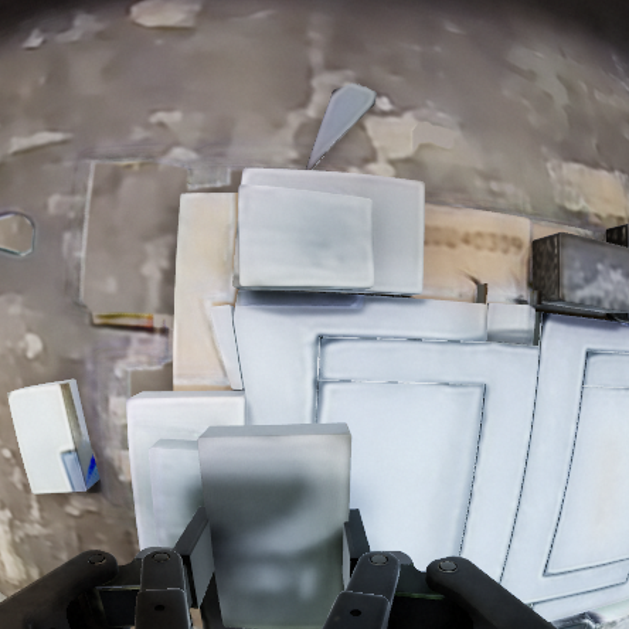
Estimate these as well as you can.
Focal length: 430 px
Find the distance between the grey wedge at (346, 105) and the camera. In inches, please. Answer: 8.3 inches
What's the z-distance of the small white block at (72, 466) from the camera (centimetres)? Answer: 19.3 centimetres
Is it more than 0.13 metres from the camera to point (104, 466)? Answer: yep
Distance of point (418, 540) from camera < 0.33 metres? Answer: yep
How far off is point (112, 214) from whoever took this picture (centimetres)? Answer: 21.3 centimetres
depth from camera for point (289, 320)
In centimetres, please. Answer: 18.6 centimetres
